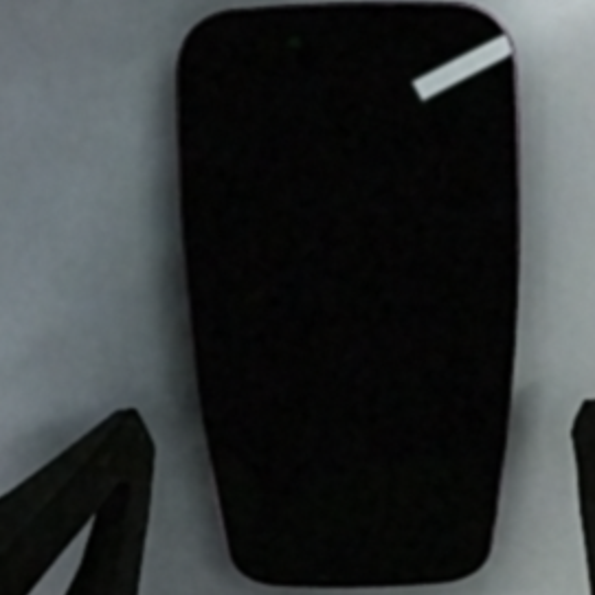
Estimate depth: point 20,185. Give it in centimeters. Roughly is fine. Maybe 11 cm.
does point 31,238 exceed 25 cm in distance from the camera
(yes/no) no
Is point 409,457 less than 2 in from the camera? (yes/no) no
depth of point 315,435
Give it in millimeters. Roughly 113 mm.
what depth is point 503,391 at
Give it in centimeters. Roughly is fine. Depth: 10 cm.
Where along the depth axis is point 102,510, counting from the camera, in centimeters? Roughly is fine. It's 9 cm away.
